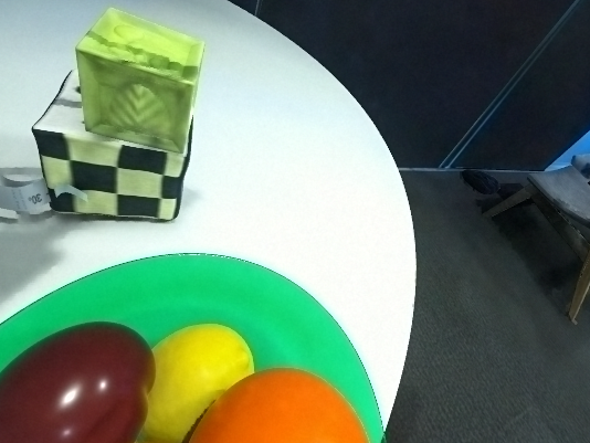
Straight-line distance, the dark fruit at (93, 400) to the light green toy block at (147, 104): 14.4 centimeters.
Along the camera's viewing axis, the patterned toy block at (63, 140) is 18.8 centimeters out.
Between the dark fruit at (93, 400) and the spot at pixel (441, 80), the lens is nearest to the dark fruit at (93, 400).
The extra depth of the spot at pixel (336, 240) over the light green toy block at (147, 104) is 12.7 centimeters.
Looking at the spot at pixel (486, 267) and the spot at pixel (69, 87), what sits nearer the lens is the spot at pixel (69, 87).
